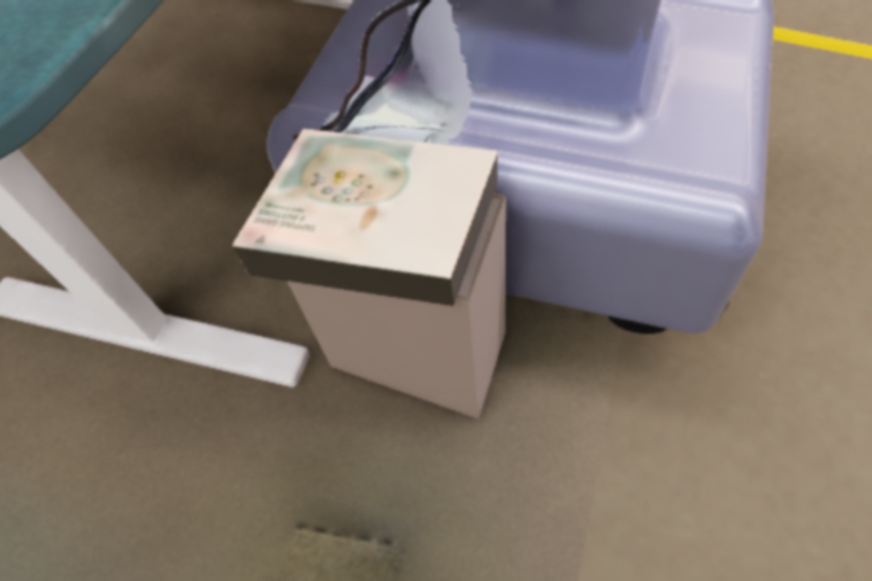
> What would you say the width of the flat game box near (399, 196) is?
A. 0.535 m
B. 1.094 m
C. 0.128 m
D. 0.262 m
D
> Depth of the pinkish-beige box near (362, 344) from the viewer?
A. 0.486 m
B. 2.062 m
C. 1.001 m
C
